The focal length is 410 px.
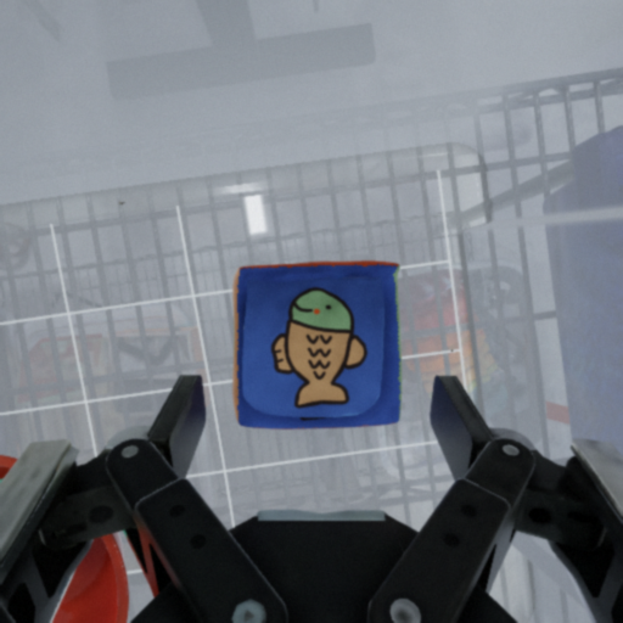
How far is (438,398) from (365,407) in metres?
0.05

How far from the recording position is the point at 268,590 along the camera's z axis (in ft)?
0.23

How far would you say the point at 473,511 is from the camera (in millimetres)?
85

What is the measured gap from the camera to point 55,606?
96 mm

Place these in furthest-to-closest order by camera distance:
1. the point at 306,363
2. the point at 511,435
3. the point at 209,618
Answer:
the point at 306,363 → the point at 511,435 → the point at 209,618

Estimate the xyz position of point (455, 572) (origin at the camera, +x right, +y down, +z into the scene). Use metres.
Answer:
(0.026, 0.047, 0.073)

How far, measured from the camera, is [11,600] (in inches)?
3.40

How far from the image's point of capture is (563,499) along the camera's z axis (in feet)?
0.33

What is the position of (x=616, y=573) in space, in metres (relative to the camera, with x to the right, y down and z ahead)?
(0.064, 0.055, 0.087)

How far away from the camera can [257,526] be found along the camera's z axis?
0.09 meters

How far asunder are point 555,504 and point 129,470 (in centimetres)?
10.7

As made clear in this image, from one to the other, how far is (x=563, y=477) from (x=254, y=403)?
0.12 m

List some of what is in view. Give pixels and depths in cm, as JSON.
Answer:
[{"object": "colourful cube toy", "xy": [287, 377], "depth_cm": 18.2}]

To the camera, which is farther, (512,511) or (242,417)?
(242,417)

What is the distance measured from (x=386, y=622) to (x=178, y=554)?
0.04 metres

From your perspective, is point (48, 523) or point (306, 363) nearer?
point (48, 523)

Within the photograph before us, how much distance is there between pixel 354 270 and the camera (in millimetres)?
189

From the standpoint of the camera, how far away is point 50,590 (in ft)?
0.32
